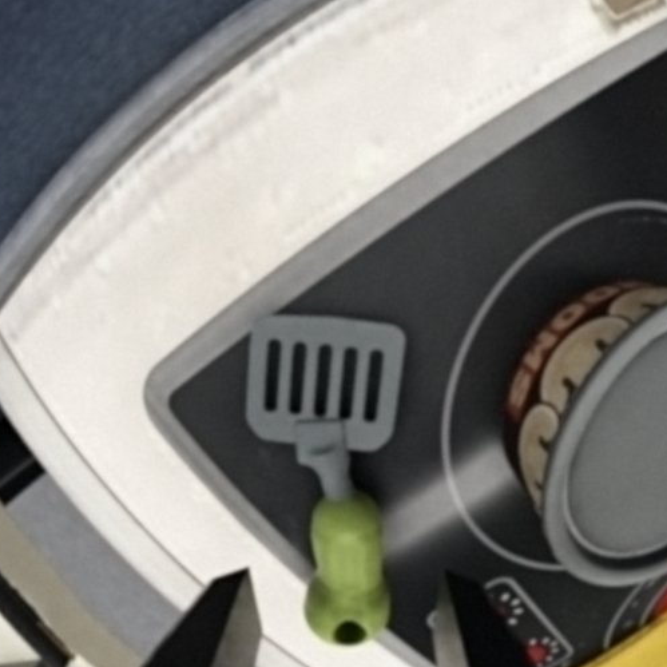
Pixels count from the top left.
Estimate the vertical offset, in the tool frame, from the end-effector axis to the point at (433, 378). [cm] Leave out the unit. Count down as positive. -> -5.1
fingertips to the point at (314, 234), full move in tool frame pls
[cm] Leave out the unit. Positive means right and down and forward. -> (-0.7, -8.4, 2.2)
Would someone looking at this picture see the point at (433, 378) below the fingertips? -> No
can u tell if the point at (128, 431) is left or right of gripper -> left
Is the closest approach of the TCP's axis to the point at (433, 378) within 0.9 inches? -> No
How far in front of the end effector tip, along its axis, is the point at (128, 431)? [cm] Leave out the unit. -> 2.1
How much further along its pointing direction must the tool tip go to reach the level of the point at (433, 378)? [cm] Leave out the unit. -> 2.0
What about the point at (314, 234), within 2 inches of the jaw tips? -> No
